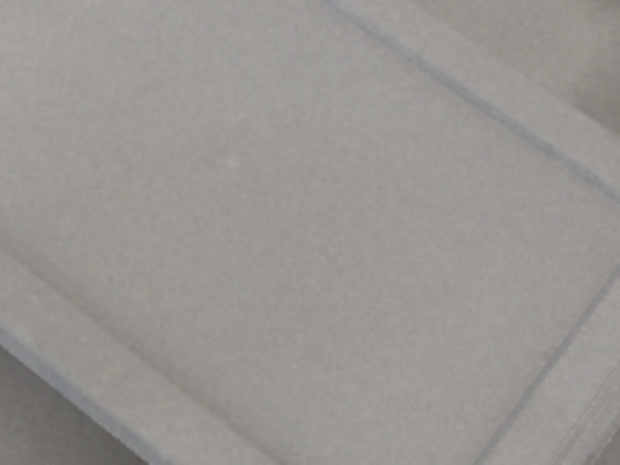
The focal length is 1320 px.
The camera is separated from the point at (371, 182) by 0.49 m.
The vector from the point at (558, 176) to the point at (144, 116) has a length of 0.16 m.
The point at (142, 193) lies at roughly 0.48 m from the camera.
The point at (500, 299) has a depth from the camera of 0.47 m.
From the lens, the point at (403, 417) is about 0.45 m away.
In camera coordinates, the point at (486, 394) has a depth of 0.46 m.
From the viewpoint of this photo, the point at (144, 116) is 0.50 m away.
